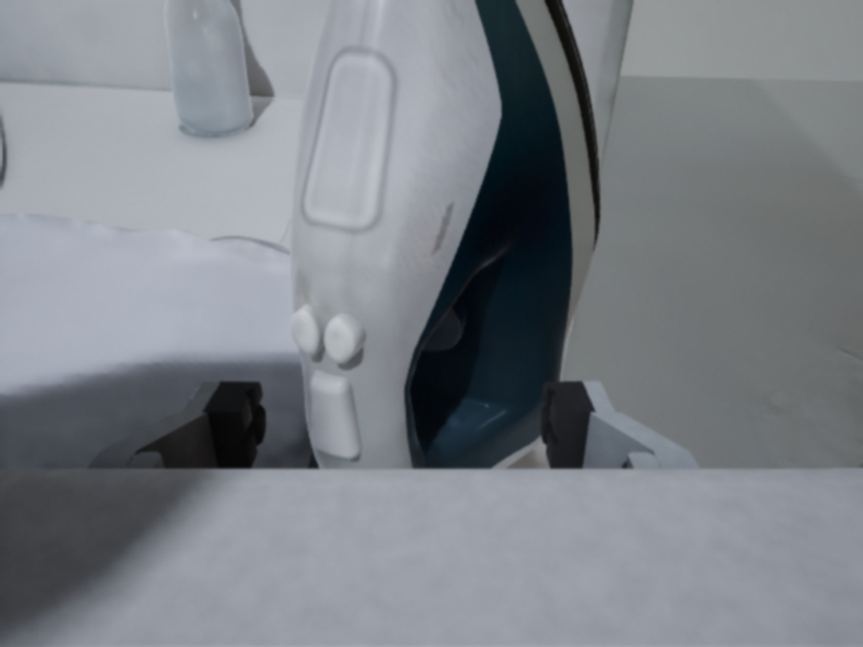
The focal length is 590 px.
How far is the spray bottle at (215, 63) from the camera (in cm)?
53.6
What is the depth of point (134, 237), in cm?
35.9
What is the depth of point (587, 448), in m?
0.148
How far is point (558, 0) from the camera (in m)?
0.163
